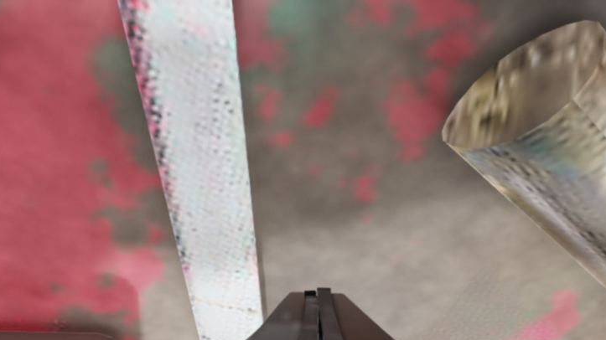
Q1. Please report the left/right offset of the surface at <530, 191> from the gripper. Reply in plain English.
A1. 0.052 m to the right or so.

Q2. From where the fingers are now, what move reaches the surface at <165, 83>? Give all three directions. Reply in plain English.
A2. 0.035 m to the left, 0.035 m up and 0.044 m forward in the gripper frame.

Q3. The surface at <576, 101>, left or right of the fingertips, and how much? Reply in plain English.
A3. Around 0.053 m to the right.

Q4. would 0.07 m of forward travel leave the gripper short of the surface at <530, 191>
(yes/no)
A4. No

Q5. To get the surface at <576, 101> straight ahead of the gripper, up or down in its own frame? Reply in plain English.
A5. In the gripper frame, the vertical direction toward the surface at <576, 101> is up.

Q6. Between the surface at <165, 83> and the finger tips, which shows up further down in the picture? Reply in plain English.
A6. The finger tips are further down in the picture.

